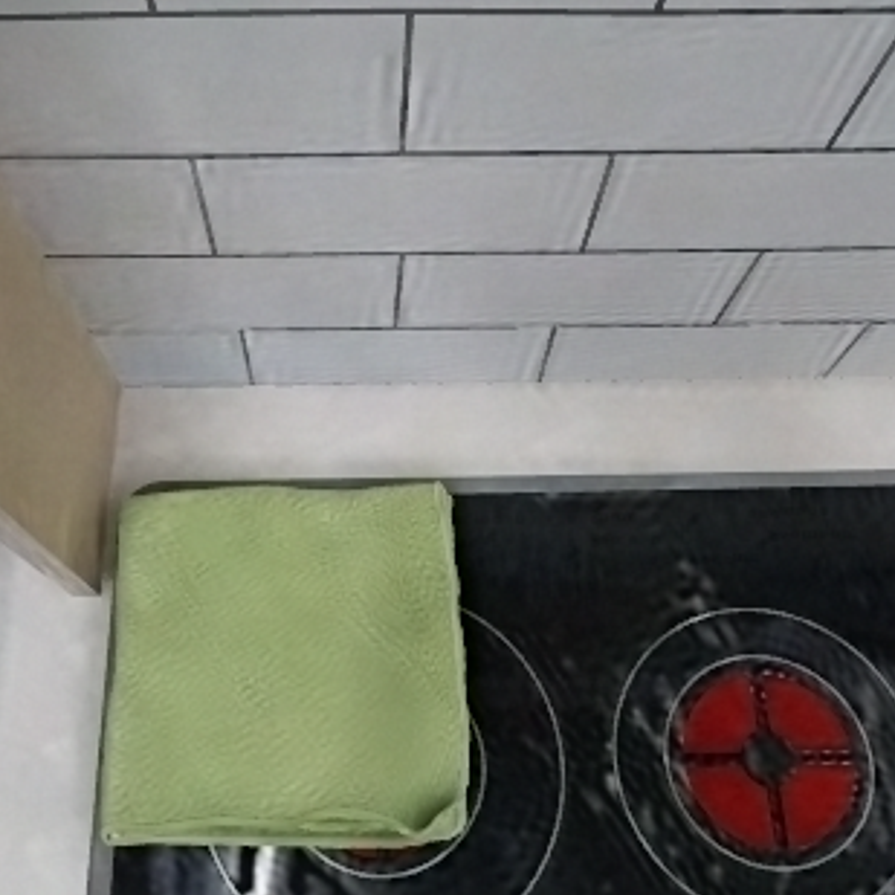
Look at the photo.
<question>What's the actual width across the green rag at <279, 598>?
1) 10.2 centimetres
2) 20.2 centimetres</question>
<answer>1) 10.2 centimetres</answer>
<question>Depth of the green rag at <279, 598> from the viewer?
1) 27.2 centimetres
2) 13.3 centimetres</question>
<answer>1) 27.2 centimetres</answer>
